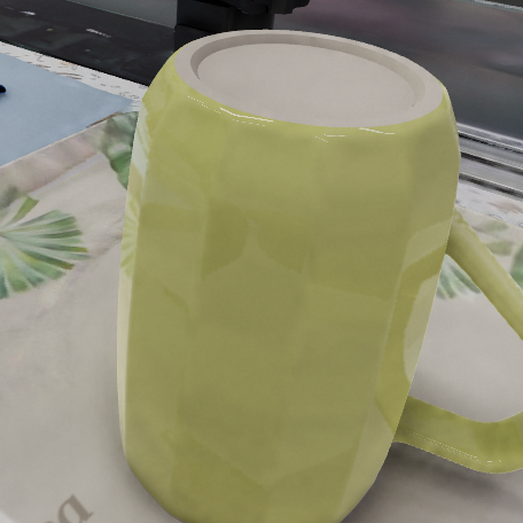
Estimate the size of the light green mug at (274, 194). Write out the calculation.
True size ≈ 12.2 cm
Edges: (221, 33), (371, 485)
Size in pixels = √((371 - 221)² + (485 - 33)²) = 476 px
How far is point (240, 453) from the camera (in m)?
0.14
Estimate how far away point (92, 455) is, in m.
0.17
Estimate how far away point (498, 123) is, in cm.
42.5
